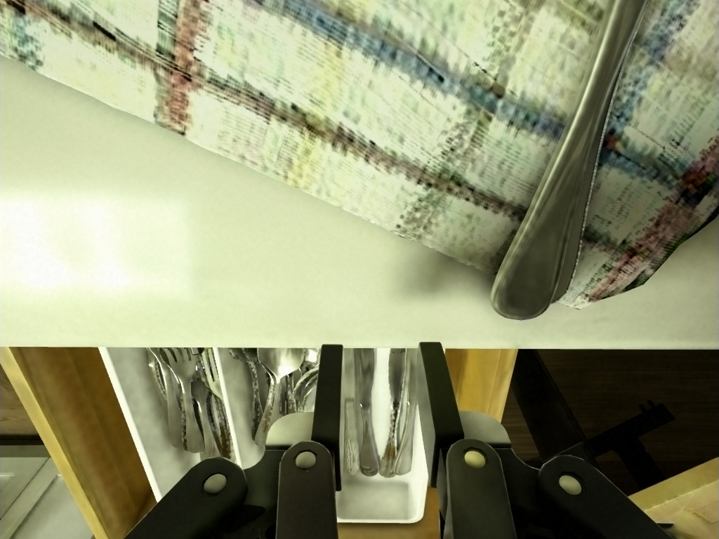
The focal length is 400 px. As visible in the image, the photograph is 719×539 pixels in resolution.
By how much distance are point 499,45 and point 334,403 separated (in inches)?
4.51

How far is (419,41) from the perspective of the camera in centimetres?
11.9

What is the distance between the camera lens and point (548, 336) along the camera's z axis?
0.567 feet

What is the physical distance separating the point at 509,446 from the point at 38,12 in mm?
178

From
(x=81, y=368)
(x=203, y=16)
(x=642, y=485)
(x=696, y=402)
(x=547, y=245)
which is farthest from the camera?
(x=696, y=402)

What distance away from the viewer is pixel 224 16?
11.6cm

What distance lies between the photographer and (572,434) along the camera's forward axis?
70.4cm

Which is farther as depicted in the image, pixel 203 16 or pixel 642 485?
pixel 642 485

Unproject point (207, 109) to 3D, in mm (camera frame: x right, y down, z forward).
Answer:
(-49, -51, 127)

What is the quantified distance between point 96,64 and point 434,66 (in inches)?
4.06

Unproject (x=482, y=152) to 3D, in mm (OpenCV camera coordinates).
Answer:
(41, -39, 133)

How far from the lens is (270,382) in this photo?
36.7cm

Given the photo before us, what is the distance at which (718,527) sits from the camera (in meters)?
0.534

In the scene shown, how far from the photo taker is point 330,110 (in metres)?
0.128

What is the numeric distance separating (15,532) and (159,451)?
50.41 inches

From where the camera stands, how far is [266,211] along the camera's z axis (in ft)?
0.481

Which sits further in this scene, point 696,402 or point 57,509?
point 696,402
